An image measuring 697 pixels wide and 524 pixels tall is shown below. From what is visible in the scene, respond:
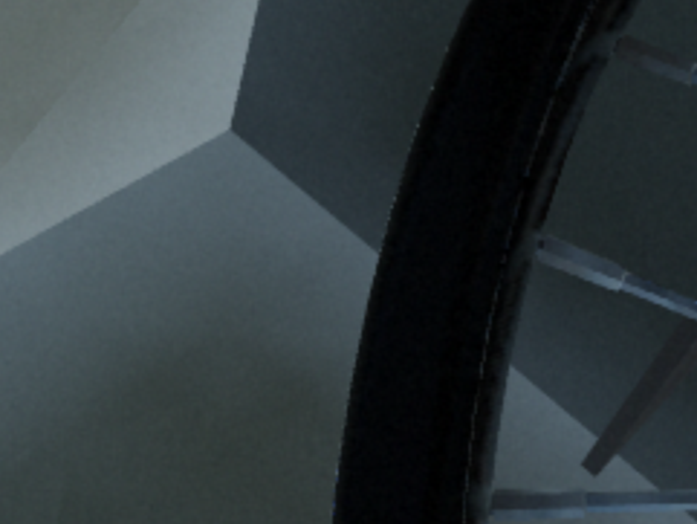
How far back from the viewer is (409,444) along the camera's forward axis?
133 millimetres

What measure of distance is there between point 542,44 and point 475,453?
5.0cm

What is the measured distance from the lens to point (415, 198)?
14.3cm

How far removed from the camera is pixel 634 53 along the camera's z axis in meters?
0.171

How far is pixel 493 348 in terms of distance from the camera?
14.3cm

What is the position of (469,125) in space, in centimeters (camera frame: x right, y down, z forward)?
(1.4, -1.6, 14.6)

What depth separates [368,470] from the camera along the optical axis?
132 mm

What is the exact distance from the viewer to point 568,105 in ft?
0.511

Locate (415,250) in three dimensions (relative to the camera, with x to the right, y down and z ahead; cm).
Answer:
(0.8, -0.1, 14.1)

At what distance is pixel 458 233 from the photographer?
0.141 m

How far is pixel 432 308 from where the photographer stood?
0.453 feet

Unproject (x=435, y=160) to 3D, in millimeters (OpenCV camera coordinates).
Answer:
(10, -12, 145)

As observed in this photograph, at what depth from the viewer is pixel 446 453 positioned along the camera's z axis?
0.134 m
